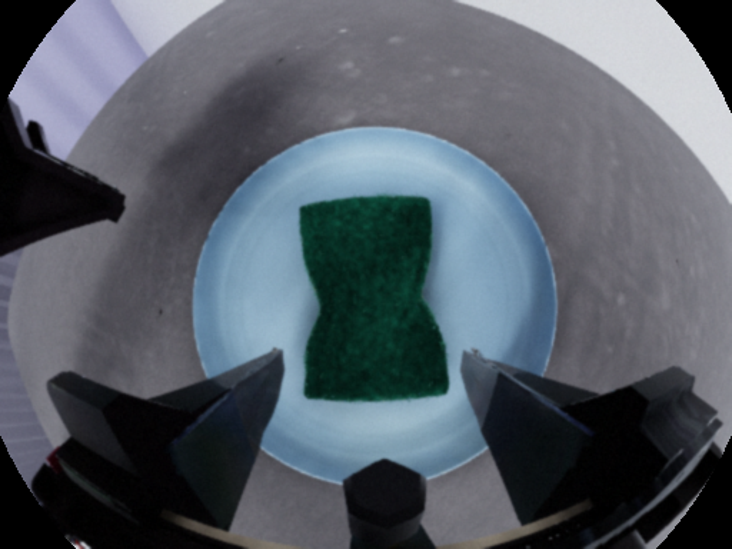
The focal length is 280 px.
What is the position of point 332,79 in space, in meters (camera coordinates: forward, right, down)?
(0.200, -0.030, -0.172)

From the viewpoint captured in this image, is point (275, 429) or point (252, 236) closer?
point (275, 429)

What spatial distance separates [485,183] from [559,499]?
158 millimetres

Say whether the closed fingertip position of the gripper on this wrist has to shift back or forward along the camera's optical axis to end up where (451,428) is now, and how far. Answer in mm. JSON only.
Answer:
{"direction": "forward", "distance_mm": 19}

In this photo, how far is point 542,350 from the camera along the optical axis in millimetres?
120

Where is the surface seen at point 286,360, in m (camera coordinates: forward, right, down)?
(0.142, -0.043, 0.047)

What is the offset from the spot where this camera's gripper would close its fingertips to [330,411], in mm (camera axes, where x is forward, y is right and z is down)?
(27, -22, 36)

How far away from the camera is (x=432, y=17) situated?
9.12 inches

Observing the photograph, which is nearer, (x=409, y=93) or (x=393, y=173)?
(x=393, y=173)

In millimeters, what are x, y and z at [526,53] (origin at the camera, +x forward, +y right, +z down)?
(212, 191, -263)

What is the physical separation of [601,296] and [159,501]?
0.241 m

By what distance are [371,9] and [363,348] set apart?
0.399 m

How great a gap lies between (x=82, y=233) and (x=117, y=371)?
0.165 m

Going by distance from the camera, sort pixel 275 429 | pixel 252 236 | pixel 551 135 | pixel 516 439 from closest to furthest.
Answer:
pixel 516 439
pixel 275 429
pixel 252 236
pixel 551 135

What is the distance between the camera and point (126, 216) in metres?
0.178

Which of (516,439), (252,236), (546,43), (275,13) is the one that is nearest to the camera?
(516,439)

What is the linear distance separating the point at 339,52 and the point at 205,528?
0.327m

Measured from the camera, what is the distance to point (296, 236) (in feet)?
0.521

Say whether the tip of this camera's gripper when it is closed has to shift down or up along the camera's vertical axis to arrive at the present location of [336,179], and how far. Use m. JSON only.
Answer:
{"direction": "up", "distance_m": 0.097}

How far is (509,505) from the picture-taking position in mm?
116

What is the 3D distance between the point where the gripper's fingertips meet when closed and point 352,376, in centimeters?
1.2

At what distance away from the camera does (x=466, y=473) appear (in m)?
0.125

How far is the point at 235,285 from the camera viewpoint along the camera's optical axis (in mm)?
151

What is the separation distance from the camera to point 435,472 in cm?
10.6

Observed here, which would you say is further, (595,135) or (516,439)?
(595,135)

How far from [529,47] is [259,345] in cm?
42.4

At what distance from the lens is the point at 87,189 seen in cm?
7.1
